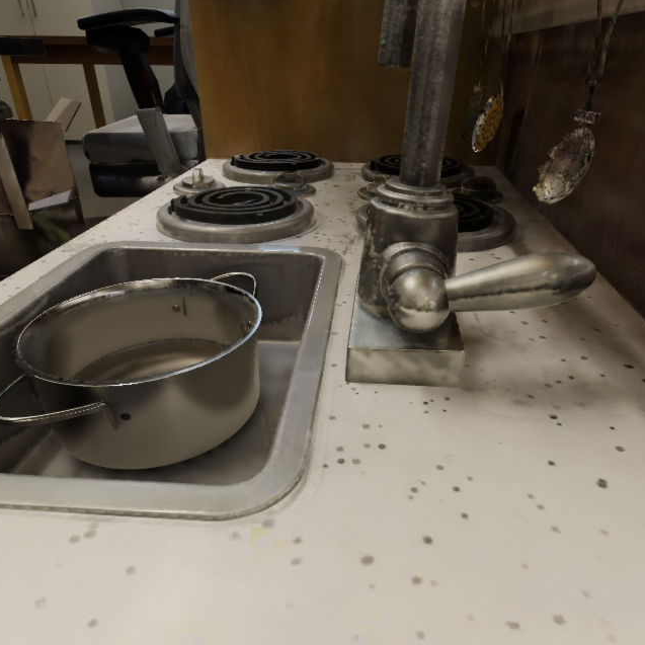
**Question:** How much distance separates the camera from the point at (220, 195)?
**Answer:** Around 450 mm

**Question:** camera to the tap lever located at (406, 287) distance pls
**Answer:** Around 192 mm

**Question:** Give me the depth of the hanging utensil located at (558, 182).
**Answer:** Around 269 mm

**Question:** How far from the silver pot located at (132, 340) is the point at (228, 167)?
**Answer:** Around 311 mm

